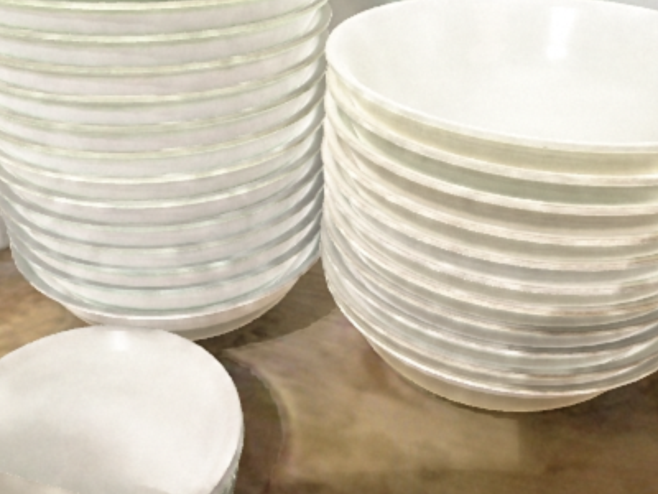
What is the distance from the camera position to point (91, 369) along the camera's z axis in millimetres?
330

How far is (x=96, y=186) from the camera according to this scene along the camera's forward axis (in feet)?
0.975

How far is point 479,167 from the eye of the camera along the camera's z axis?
0.786ft

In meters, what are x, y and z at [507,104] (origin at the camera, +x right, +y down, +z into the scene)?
(0.087, -0.069, 0.365)

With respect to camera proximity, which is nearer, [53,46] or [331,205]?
[53,46]

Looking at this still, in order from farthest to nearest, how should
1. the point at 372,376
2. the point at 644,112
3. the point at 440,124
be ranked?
the point at 372,376 → the point at 644,112 → the point at 440,124

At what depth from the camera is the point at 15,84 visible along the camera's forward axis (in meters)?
0.285

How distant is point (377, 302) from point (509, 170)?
90mm

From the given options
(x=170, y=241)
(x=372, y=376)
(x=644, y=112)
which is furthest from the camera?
(x=372, y=376)

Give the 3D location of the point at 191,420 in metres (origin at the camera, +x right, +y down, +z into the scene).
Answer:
(-0.060, 0.076, 0.308)

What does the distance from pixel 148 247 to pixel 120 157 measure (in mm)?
45

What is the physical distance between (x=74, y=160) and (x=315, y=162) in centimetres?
12.1

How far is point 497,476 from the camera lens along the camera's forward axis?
331mm

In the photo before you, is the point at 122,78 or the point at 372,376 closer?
the point at 122,78

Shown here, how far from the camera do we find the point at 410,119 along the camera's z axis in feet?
0.823

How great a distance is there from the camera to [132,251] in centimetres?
30.8

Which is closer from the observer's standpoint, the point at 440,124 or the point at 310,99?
the point at 440,124

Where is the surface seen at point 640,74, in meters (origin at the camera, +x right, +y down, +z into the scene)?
(0.143, -0.079, 0.348)

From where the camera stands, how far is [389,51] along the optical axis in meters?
0.347

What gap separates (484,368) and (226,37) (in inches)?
6.42

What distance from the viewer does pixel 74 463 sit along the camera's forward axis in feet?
0.941

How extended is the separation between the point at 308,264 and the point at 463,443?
0.115 metres

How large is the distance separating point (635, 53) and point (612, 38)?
0.045 ft
